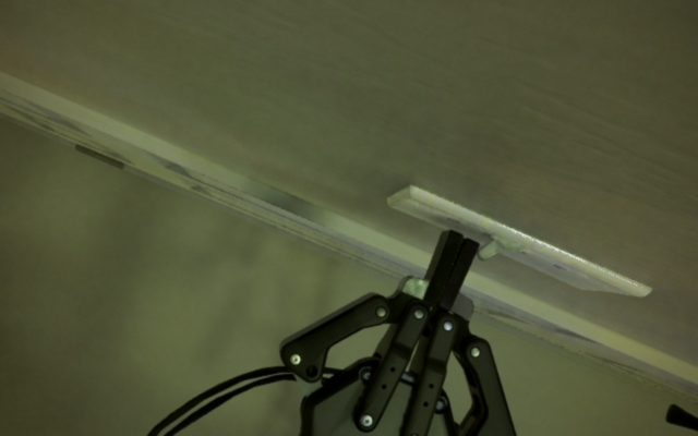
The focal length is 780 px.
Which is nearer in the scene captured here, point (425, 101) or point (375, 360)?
point (425, 101)

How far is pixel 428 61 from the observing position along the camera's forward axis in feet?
0.596

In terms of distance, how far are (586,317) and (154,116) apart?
0.406 meters

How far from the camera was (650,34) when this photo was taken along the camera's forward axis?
0.406 ft

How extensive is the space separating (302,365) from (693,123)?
0.257 m

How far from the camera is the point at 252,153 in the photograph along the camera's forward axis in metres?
0.503

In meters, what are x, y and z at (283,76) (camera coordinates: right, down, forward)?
(-0.022, -0.046, 0.257)

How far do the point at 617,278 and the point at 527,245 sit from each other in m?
0.045

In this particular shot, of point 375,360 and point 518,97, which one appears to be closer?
point 518,97

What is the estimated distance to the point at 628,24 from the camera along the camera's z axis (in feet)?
0.406

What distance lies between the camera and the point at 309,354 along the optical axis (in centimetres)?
37.7

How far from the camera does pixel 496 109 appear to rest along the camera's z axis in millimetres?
196

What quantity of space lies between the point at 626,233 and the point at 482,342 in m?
0.127

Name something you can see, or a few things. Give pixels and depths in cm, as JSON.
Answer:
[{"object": "light switch toggle", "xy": [498, 246], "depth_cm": 40.0}]

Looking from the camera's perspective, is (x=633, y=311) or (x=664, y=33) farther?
(x=633, y=311)

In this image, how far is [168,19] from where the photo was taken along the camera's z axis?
0.244m

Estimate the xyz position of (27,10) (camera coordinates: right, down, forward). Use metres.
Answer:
(-0.136, -0.088, 0.331)

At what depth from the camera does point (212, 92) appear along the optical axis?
34.2 cm
